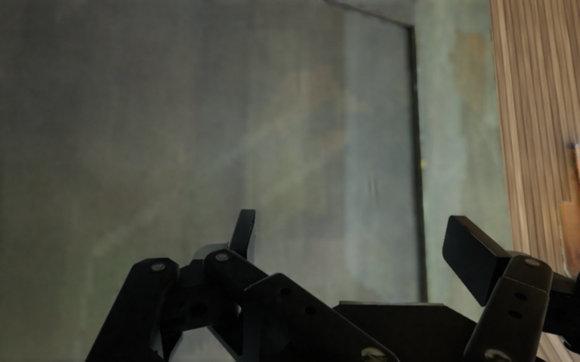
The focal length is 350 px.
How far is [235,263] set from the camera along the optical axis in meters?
0.108

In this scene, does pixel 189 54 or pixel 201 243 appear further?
pixel 189 54

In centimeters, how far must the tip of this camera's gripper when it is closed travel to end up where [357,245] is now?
11.8

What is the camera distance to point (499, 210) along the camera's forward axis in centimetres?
35.1

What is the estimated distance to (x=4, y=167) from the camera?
20.9 cm

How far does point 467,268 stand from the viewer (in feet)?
0.462

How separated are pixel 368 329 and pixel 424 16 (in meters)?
0.356

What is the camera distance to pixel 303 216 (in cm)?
27.0

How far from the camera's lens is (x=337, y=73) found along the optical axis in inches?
12.14

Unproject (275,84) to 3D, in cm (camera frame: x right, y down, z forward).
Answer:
(-1.2, -7.8, 28.4)

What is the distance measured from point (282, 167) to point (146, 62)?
0.407 ft

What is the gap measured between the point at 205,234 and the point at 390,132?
0.609ft

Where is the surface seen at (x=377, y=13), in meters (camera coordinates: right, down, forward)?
(0.084, -0.160, 0.333)

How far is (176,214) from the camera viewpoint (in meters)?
0.237

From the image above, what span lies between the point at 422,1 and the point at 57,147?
353 millimetres

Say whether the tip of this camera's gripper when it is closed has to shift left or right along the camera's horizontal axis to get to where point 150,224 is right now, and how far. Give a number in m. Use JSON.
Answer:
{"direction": "left", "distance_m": 0.119}

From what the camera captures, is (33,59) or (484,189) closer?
(33,59)

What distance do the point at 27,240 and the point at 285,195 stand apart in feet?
0.539

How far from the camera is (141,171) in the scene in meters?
0.235

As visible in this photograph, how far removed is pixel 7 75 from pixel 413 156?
1.018 ft

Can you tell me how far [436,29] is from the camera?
35.9cm

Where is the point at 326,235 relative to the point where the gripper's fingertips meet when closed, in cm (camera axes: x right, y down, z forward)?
(0.1, 2.4, 10.2)

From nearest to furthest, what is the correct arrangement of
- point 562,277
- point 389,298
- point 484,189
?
point 562,277 < point 389,298 < point 484,189

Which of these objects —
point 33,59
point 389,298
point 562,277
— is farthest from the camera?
point 389,298

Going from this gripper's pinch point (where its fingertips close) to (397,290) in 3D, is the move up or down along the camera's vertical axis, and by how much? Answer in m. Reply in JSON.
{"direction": "down", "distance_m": 0.071}

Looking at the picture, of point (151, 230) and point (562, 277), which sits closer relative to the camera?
point (562, 277)

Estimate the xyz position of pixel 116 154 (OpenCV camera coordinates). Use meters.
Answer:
(-0.115, -0.017, 0.232)
